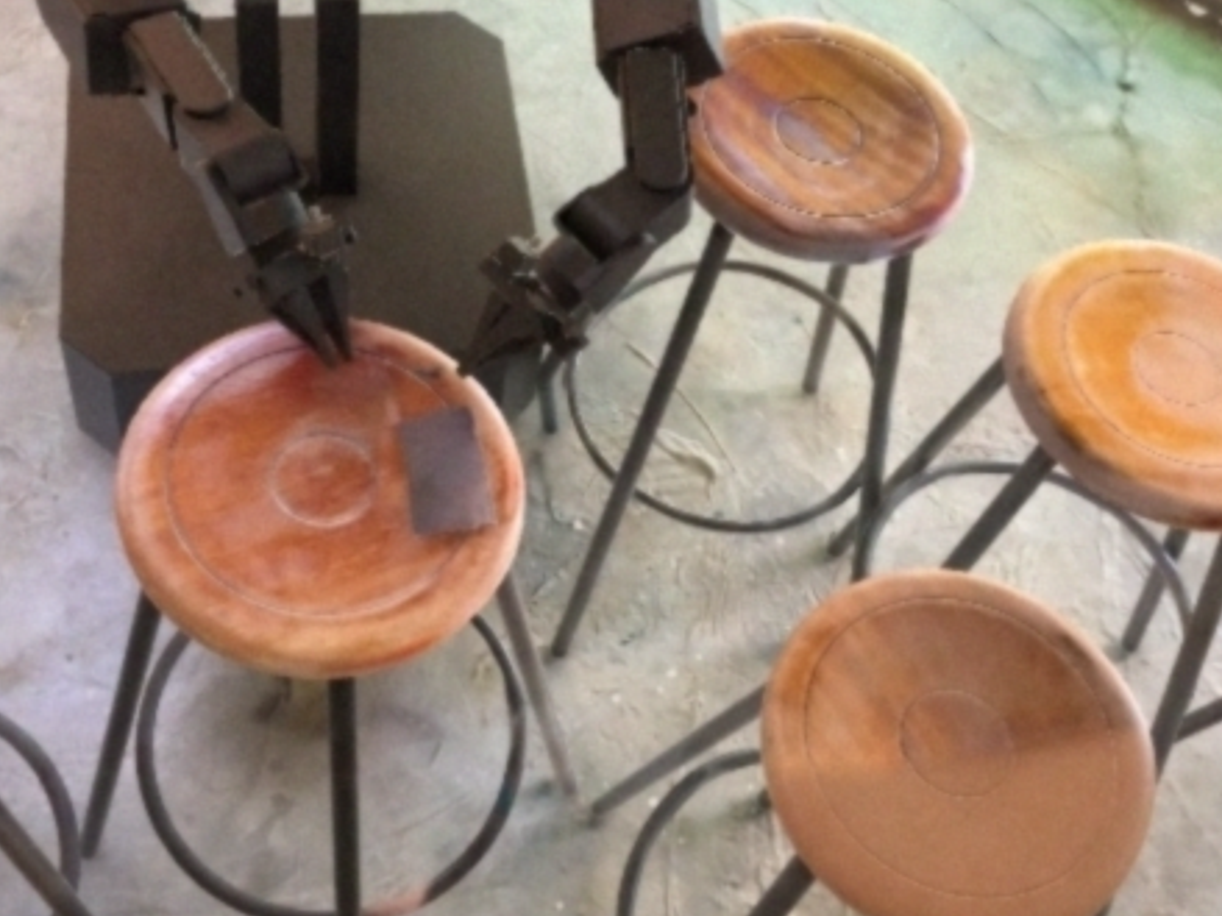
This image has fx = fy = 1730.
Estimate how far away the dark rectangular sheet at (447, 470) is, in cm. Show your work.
Physical span ≈ 6.7 cm
Edge pixels: (407, 478), (486, 464)
Span in the image = √((486 − 407)² + (478 − 464)²) = 80 px
Depth = focal length × physical span / span in the image = 1730 × 6.7 / 80 = 144.9 cm
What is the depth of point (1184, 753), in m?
2.198
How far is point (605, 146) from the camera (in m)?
2.733
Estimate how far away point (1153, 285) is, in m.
1.645
